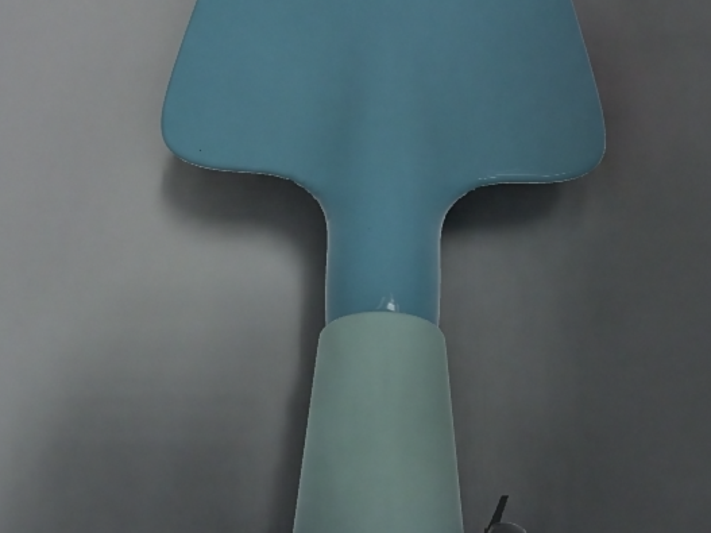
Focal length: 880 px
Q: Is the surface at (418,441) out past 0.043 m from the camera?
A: Yes.
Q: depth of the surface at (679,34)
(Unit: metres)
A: 0.16 m.
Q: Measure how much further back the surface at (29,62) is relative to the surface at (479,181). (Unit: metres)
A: 0.04 m.
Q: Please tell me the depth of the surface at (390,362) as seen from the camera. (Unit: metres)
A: 0.10 m.
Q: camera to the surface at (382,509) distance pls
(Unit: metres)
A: 0.09 m.
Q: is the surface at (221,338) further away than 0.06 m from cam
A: Yes.
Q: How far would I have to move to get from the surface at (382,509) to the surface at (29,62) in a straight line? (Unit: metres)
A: 0.12 m.
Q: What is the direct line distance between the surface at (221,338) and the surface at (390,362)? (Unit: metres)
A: 0.05 m.
